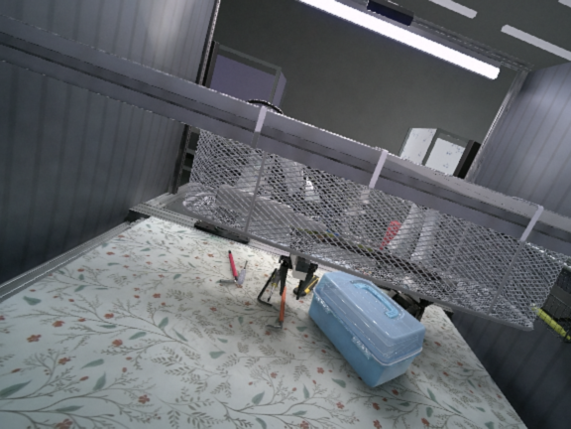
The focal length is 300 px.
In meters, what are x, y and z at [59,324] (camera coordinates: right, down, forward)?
(-0.394, 0.195, 0.568)

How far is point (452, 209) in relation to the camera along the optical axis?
231 millimetres

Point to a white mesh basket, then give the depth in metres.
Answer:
(258, 126), 0.228 metres

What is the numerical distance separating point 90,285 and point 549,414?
3.541 ft

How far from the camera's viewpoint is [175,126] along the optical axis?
1172 millimetres

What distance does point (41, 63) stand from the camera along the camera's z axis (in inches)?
9.23

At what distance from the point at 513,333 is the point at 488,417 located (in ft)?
0.946

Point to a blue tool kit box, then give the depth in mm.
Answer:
[370,322], 626 mm

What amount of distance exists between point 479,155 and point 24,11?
1381mm

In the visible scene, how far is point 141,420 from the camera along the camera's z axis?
0.451m

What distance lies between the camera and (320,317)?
755mm

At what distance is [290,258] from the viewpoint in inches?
30.55

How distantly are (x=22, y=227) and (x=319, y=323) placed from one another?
2.234 ft

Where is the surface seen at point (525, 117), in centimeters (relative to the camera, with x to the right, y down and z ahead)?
(87.6, -35.0, 99.6)

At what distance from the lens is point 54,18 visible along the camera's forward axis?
564 millimetres

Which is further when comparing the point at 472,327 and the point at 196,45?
the point at 196,45

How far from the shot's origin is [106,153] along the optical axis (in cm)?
83.1

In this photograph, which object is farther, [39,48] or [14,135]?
[14,135]

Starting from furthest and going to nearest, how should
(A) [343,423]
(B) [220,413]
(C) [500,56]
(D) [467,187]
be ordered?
(C) [500,56] → (A) [343,423] → (B) [220,413] → (D) [467,187]
